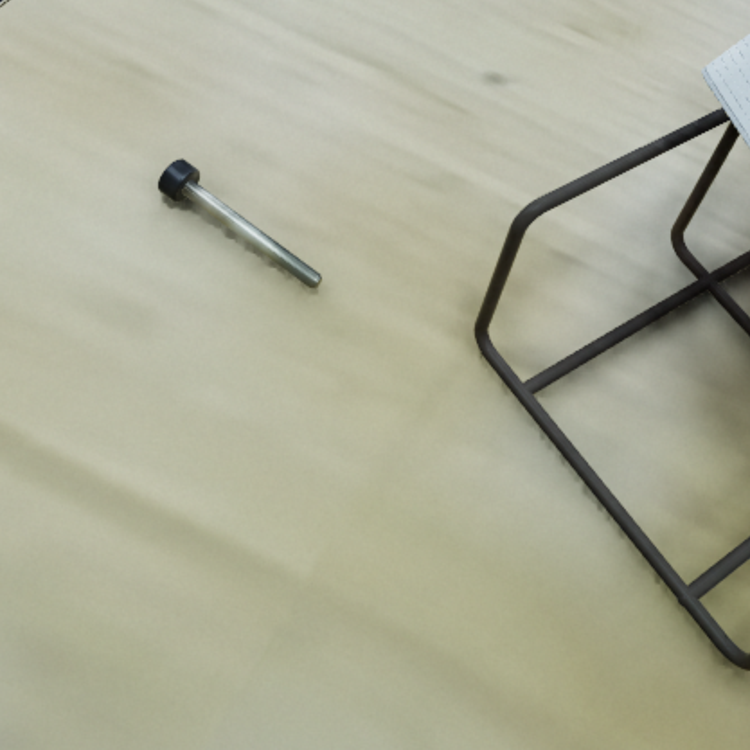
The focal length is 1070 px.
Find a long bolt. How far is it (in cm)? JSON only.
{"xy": [175, 180], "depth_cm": 25.6}
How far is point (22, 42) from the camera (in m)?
0.283
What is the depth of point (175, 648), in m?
0.203
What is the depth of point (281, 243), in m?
0.264
